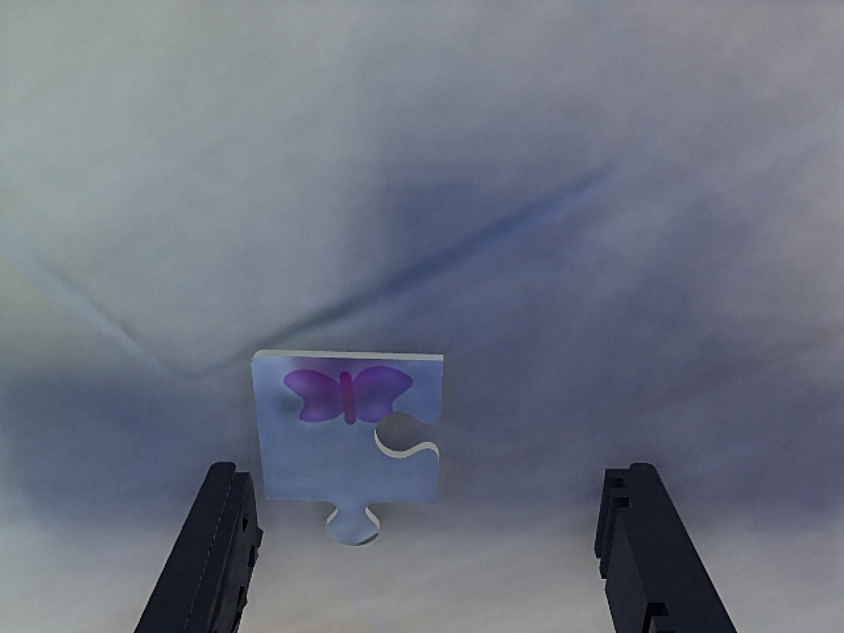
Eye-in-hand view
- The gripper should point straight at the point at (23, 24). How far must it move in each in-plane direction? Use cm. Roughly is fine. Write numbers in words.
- left: five centimetres, up: seven centimetres
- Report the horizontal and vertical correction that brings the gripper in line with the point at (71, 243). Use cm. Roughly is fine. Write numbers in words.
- left: five centimetres, up: four centimetres
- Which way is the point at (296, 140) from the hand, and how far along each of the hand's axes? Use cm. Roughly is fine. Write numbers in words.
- left: two centimetres, up: five centimetres, forward: one centimetre
